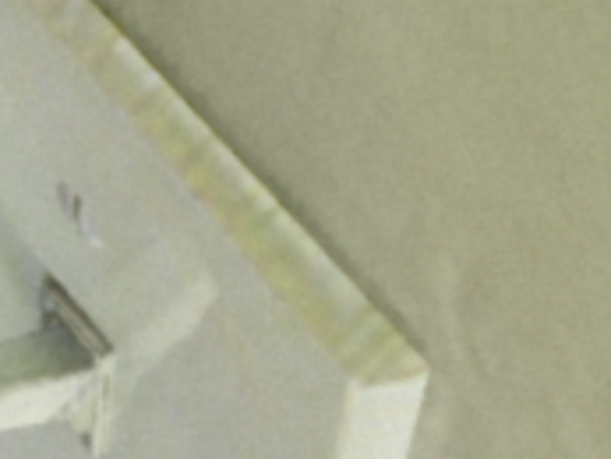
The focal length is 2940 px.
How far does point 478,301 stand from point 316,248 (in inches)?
0.80

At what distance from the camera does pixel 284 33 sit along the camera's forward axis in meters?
0.216

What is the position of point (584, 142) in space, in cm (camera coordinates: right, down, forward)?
(1.8, -0.6, 18.8)

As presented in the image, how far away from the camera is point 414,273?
0.221m

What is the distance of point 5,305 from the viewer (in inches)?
11.84

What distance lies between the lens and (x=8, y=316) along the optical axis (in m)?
0.302

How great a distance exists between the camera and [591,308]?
7.90 inches

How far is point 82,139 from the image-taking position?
25.2 cm

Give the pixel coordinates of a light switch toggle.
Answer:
[61,390]

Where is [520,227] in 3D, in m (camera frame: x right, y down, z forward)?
(0.015, 0.000, 0.202)

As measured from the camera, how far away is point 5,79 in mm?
260

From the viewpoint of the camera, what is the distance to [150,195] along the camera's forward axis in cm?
24.5
